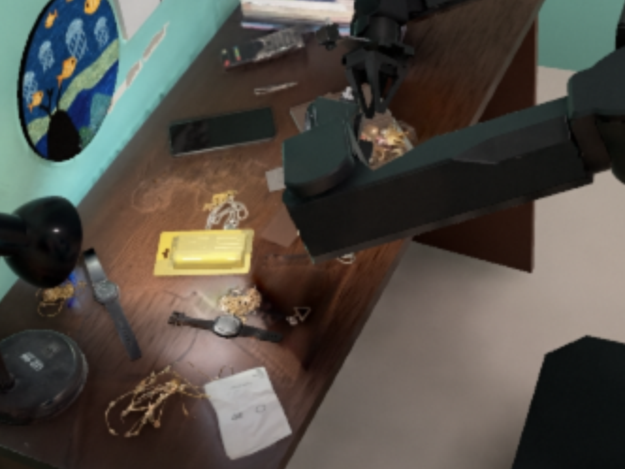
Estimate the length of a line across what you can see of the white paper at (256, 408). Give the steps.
Physical size ≈ 8.2 cm
Edges: (218, 422), (279, 401)
Apparent size = √((279 - 218)² + (422 - 401)²) = 65 px
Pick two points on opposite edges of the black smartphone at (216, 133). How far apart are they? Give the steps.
Physical size ≈ 16.7 cm
Edges: (169, 143), (274, 123)
Apparent size = √((274 - 169)² + (143 - 123)²) = 107 px
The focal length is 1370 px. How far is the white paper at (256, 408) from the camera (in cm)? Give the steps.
Depth = focal length × physical size / apparent size = 1370 × 8.2 / 65 = 172.8 cm
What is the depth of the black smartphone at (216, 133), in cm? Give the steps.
Depth = focal length × physical size / apparent size = 1370 × 16.7 / 107 = 213.8 cm
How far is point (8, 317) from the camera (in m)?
1.909
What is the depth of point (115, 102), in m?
2.146
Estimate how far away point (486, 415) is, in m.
2.631
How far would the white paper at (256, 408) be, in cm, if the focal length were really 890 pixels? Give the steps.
Depth = focal length × physical size / apparent size = 890 × 8.2 / 65 = 112.3 cm
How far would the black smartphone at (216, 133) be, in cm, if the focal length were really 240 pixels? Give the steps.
Depth = focal length × physical size / apparent size = 240 × 16.7 / 107 = 37.5 cm
